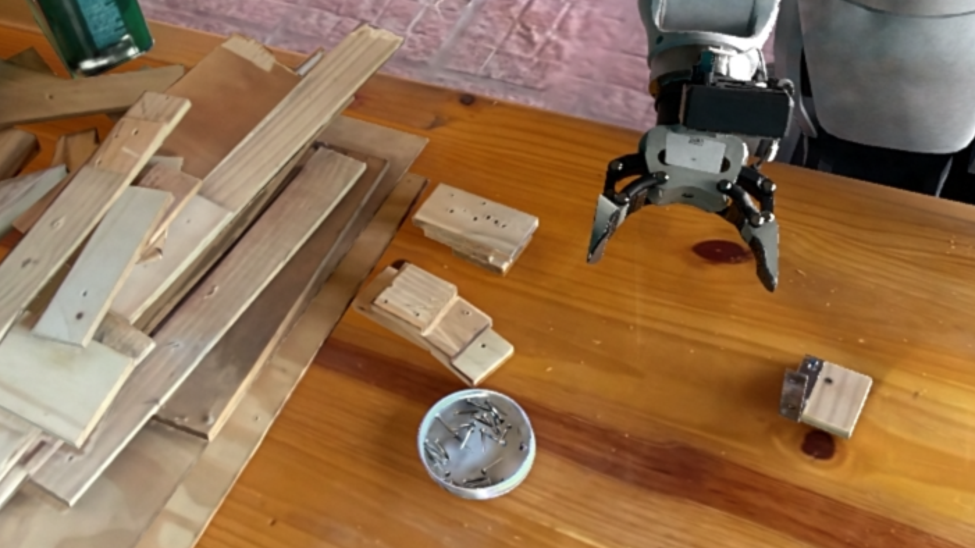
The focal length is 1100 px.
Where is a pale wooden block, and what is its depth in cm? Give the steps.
Position in the image: (449, 205)
Edges: (425, 201), (527, 241)
Span in pixels = sqrt((527 - 425)^2 + (241 - 201)^2) = 110 px
Actual span ≈ 10.3 cm
Distance = focal length * actual span / span in pixels = 1100 * 10.3 / 110 = 103.0 cm
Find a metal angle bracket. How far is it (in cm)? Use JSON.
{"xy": [789, 399], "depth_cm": 80.2}
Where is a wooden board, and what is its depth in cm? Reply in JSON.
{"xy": [134, 295], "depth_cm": 95.5}
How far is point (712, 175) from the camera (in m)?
0.802
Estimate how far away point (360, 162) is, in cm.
106.8
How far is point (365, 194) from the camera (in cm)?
104.9
